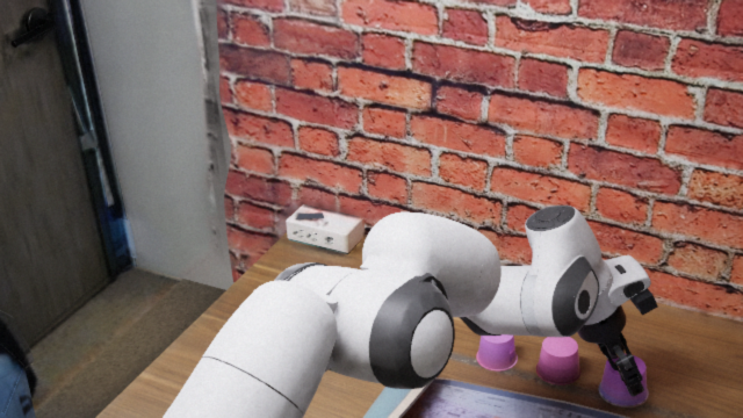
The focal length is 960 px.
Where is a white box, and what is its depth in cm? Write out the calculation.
Location: (301, 228)
Endpoints: (287, 219), (363, 237)
Size in pixels = sqrt((363 - 287)**2 + (237 - 219)**2) = 78 px
True size ~ 15.3 cm
Distance = focal length * true size / size in pixels = 960 * 15.3 / 78 = 188.3 cm
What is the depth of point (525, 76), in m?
1.595
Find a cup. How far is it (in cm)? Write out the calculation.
Location: (561, 368)
Endpoints: (538, 361), (579, 361)
Size in pixels = 579 - 538 = 41 px
True size ~ 6.3 cm
Distance = focal length * true size / size in pixels = 960 * 6.3 / 41 = 147.5 cm
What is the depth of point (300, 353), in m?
0.870
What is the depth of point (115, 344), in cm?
304.3
